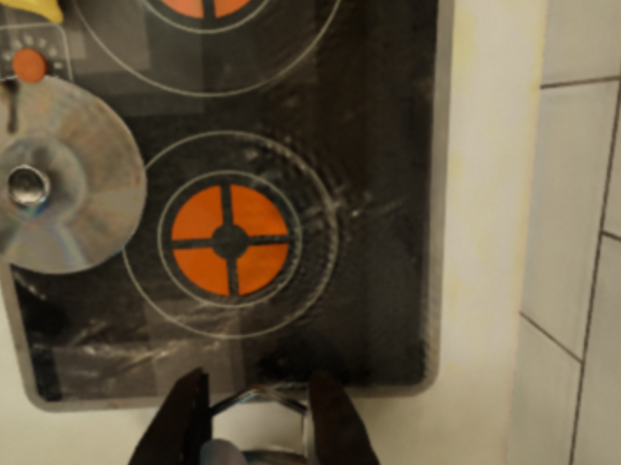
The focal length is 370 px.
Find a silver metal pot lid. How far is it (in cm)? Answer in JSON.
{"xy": [57, 213], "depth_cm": 15.0}
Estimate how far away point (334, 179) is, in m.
0.151
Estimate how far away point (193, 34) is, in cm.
14.0
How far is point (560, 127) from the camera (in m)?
0.138
